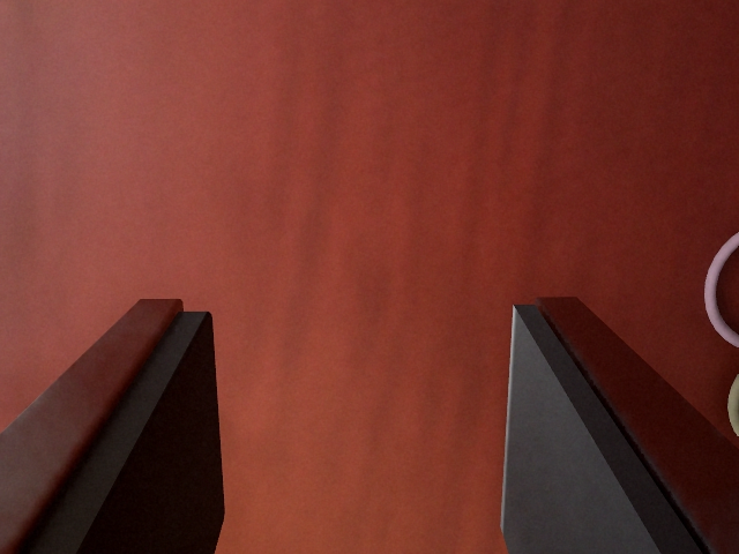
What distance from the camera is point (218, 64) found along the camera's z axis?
11.2 centimetres

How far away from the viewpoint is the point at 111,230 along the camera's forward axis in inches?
4.64

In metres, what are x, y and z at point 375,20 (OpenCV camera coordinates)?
(0.001, -0.037, 0.110)

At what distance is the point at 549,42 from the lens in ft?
0.363

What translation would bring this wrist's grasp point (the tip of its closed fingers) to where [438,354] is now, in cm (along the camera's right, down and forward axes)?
(1.2, -0.1, 4.6)

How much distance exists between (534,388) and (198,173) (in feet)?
0.230

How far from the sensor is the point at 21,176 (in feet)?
0.381

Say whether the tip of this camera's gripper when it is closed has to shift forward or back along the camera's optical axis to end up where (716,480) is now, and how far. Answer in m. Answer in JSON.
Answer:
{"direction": "back", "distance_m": 0.033}

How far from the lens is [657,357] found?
0.398ft

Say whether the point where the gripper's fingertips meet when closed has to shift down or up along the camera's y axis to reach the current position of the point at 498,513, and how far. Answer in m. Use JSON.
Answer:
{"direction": "down", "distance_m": 0.026}

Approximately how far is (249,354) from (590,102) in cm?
6.5

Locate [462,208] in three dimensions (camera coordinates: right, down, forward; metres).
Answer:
(0.014, -0.010, 0.116)

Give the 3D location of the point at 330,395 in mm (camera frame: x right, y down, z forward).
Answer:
(-6, 19, 124)

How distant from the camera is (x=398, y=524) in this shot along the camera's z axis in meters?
0.129

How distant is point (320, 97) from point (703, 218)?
0.060 metres

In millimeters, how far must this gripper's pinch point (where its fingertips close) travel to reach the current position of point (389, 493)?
56

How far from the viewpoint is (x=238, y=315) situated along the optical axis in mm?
121

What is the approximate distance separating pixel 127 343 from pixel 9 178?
0.068 meters

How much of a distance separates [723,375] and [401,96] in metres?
0.067

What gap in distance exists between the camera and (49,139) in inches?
4.52

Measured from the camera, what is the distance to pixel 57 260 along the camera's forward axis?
0.119m

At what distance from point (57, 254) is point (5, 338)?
0.017 metres
